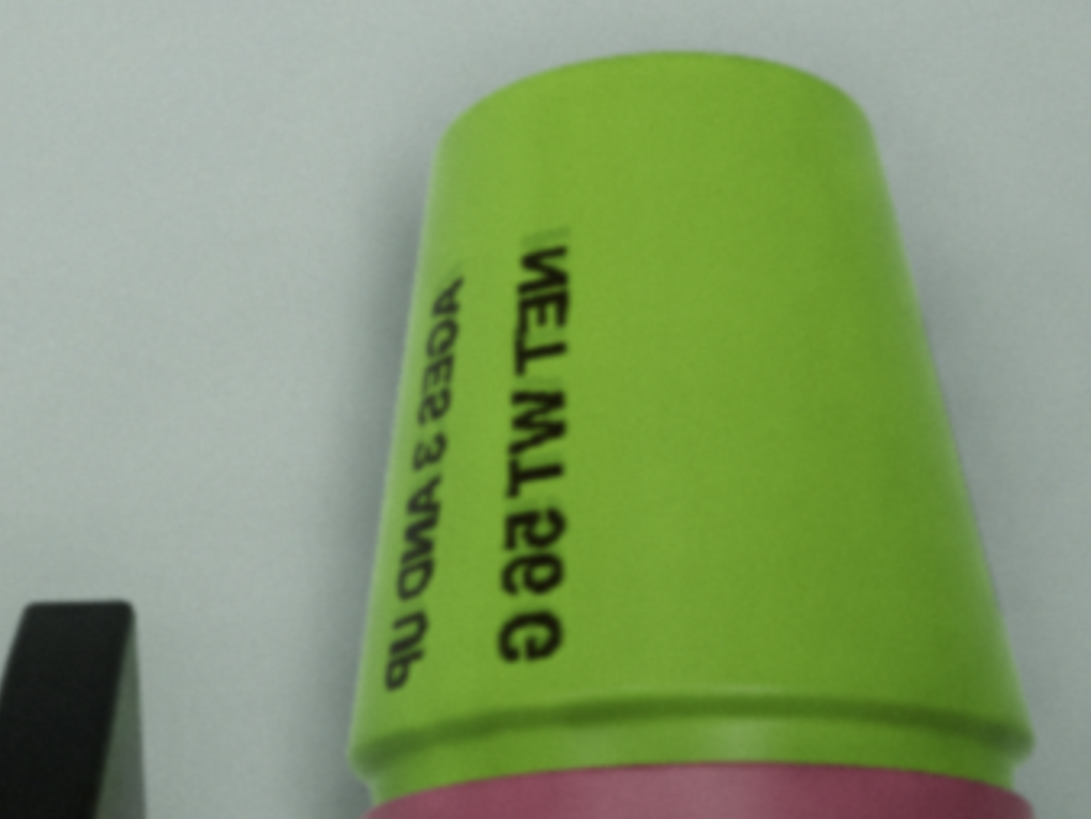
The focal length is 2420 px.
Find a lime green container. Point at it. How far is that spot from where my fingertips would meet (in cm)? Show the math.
Where the fingertips would meet: at (768, 642), depth ≈ 17.1 cm
Lime green container: at (642, 260), depth ≈ 16.5 cm
Forward = object depth − fingertip depth = 16.5 − 17.1 = -0.6 cm
Right of the fingertips ≈ -1.0 cm
Down from the fingertips ≈ -2.7 cm
Straight-line distance = √(forward² + right² + down²) = √((-0.6)² + (-1.0)² + (-2.7)²) = 2.9 cm
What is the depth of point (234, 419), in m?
0.199
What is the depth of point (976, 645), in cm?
15.8
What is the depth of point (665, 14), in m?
0.207
